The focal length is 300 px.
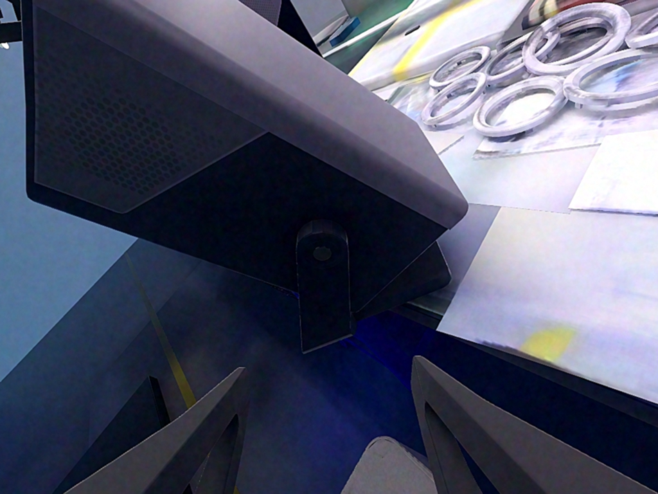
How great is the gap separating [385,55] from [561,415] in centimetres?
89.0

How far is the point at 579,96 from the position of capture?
255mm

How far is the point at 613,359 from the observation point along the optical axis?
16.1 cm

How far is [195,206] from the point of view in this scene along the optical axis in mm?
173

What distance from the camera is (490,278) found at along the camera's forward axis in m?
0.228

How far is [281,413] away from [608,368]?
116.2cm

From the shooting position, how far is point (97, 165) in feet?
0.505

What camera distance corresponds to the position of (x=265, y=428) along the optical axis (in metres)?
1.128

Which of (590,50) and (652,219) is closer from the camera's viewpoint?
(652,219)

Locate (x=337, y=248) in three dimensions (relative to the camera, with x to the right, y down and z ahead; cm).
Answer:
(0.5, 0.1, 17.7)

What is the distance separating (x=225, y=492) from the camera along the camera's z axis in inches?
3.35

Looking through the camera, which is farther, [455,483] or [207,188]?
[207,188]

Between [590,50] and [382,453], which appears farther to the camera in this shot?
[382,453]

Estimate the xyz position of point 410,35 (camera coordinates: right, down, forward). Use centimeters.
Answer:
(17.3, -45.2, 64.7)

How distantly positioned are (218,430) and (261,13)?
0.584 m

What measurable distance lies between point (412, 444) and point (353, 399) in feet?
0.759

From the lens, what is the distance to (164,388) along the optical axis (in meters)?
1.674
